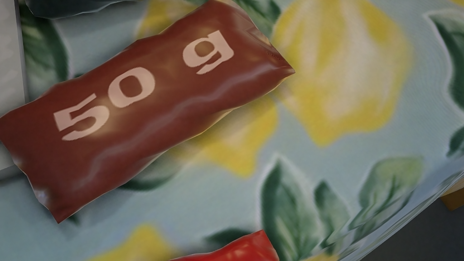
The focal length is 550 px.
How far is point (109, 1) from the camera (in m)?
0.268
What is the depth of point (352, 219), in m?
0.253
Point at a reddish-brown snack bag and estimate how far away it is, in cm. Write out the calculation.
Pixel: (117, 122)
Endpoints: (24, 173), (259, 30)
Span in pixels = sqrt((259 - 24)^2 + (173 - 30)^2) = 275 px
Actual span ≈ 12.0 cm
Depth = focal length * actual span / span in pixels = 550 * 12.0 / 275 = 24.0 cm
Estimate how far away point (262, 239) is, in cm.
23.2
